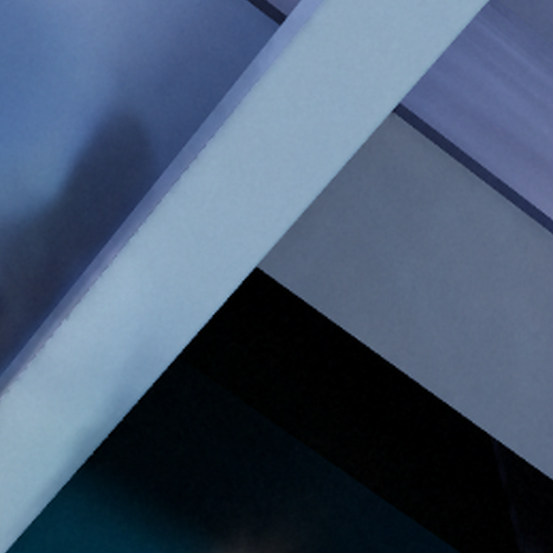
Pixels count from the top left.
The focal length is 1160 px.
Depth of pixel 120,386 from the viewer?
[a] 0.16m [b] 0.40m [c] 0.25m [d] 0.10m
[b]
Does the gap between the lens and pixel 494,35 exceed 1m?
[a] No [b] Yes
[a]
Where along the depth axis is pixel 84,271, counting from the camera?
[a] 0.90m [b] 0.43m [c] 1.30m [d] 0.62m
[b]
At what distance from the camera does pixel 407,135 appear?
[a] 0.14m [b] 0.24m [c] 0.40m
[c]
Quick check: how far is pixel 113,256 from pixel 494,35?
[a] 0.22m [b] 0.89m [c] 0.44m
[c]
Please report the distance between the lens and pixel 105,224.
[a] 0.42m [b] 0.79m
[a]
